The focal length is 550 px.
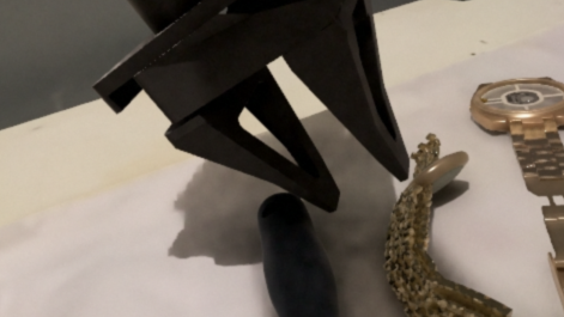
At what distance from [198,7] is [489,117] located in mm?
201

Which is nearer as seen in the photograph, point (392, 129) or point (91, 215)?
point (392, 129)

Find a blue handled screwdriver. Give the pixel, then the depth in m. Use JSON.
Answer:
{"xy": [301, 304], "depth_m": 0.187}

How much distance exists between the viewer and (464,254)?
9.00 inches

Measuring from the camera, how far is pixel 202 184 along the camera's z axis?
1.069 feet

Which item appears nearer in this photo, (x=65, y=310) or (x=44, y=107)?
(x=65, y=310)

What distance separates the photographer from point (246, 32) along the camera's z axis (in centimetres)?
17.3

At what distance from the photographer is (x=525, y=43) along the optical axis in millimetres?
435

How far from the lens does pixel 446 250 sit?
0.763 feet

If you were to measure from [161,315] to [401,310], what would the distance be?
97 millimetres

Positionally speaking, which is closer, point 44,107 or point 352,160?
point 352,160

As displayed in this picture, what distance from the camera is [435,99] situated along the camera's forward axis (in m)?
0.372

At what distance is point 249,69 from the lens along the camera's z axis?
17.5 cm

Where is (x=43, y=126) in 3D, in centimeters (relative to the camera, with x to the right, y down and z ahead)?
(-21.9, -3.0, 50.0)

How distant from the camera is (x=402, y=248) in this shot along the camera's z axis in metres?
0.215

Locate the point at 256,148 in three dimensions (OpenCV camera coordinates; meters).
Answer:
(-0.010, -0.004, 0.207)

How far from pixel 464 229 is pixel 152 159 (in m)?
0.222

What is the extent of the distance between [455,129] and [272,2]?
16.2 cm
